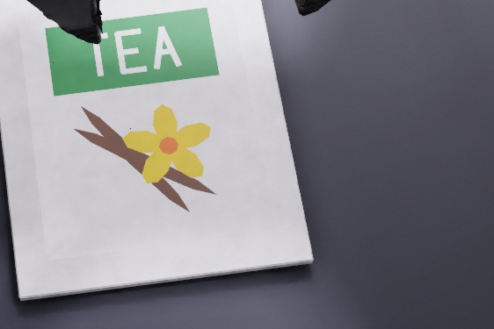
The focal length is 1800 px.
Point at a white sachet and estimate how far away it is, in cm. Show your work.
Position in the image: (201, 183)
Edges: (2, 151), (283, 115)
Size in pixels = √((283 - 2)² + (151 - 115)²) = 283 px
Actual size ≈ 6.4 cm
Distance = focal length · actual size / size in pixels = 1800 · 6.4 / 283 = 40.7 cm
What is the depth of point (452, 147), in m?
0.403
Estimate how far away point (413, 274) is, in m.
0.388
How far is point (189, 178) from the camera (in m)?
0.396
